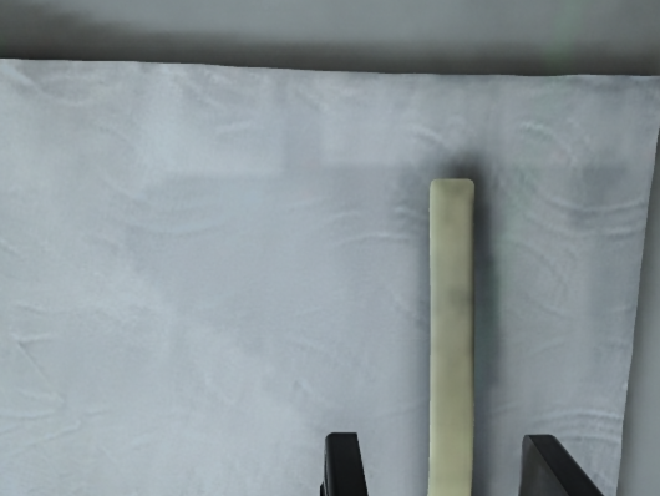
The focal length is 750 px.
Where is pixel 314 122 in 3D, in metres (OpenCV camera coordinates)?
(-0.004, -0.029, 0.177)

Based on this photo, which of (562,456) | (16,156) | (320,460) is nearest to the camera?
(562,456)

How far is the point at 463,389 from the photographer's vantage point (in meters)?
0.18

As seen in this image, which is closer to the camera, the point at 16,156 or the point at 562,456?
the point at 562,456

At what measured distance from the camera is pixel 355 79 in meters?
0.17

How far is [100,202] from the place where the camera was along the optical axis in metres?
0.18

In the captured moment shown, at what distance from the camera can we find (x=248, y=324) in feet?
0.61

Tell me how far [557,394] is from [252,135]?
0.332ft

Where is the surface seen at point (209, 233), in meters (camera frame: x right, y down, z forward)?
(-0.029, -0.003, 0.181)

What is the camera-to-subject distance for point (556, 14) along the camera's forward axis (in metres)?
0.18

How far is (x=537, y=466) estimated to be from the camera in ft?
0.50

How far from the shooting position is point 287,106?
0.17 metres

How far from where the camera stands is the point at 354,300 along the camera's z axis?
0.19 meters

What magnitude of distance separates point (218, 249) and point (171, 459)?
0.185 ft

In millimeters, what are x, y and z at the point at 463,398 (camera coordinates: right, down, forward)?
(32, 36, 179)

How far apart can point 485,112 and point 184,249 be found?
79 millimetres

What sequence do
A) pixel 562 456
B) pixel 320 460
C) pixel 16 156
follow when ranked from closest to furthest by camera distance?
pixel 562 456, pixel 16 156, pixel 320 460

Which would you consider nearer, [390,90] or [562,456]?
[562,456]

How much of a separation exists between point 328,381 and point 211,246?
4.5cm

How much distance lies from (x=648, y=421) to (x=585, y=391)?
0.02 m

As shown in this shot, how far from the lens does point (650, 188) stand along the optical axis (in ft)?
0.61

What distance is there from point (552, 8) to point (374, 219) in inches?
2.53
